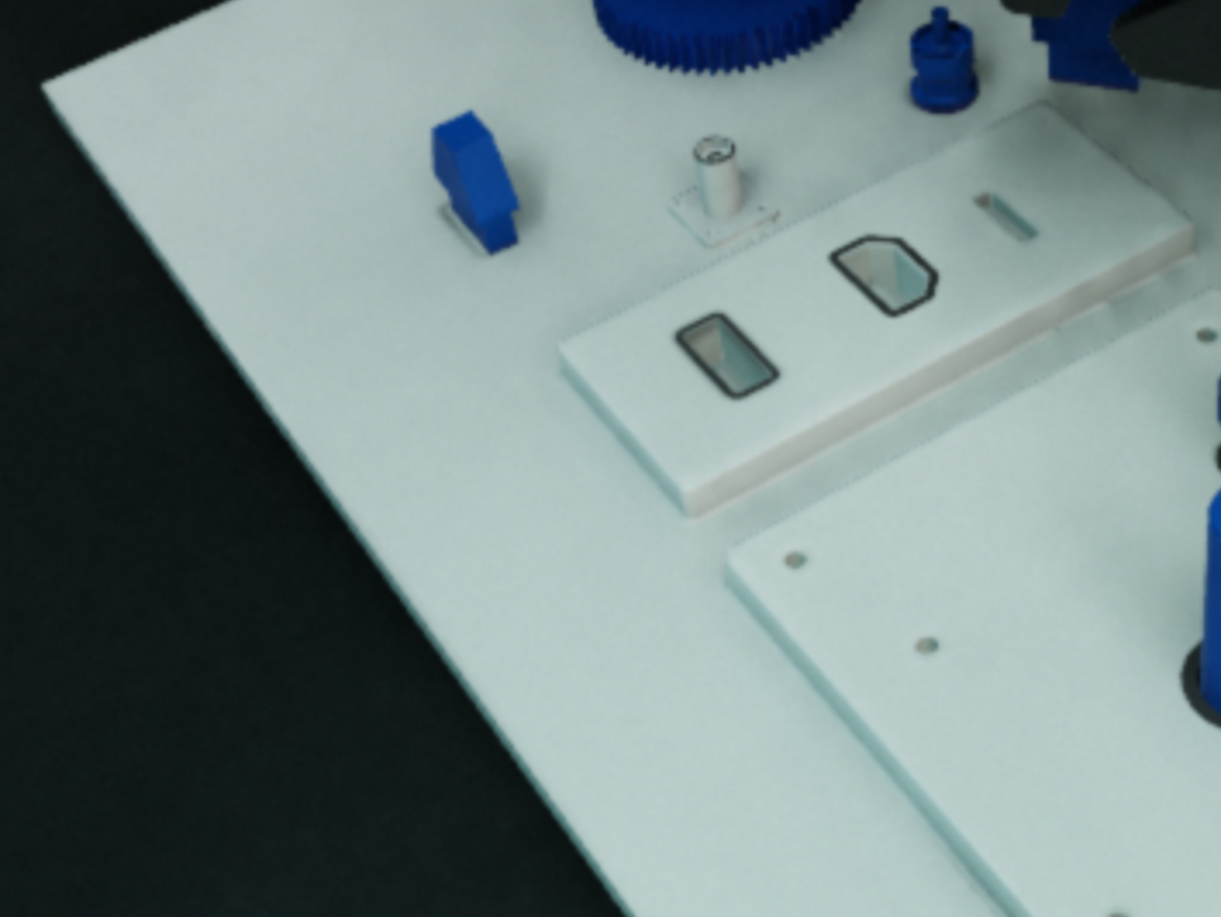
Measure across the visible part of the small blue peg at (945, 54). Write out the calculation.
Real span ≈ 2.2 cm
Edges: (945, 7), (945, 112)
Span in pixels = 112 − 7 = 105 px
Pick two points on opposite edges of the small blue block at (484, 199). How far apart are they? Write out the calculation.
Real span ≈ 2.9 cm
Edges: (445, 120), (509, 248)
Span in pixels = √((509 − 445)² + (248 − 120)²) = 143 px
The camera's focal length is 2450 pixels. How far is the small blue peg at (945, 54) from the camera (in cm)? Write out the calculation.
Distance from the camera = focal length × real span ÷ span in pixels = 2450 × 2.2 ÷ 105 = 51.3 cm
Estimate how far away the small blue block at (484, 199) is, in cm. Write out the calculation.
Distance from the camera = focal length × real span ÷ span in pixels = 2450 × 2.9 ÷ 143 = 49.7 cm
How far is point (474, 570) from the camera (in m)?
0.449
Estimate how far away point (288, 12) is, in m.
0.574
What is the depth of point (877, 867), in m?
0.394
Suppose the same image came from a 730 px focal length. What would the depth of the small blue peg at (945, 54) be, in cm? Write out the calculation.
Distance from the camera = focal length × real span ÷ span in pixels = 730 × 2.2 ÷ 105 = 15.3 cm
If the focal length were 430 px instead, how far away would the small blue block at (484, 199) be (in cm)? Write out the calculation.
Distance from the camera = focal length × real span ÷ span in pixels = 430 × 2.9 ÷ 143 = 8.7 cm
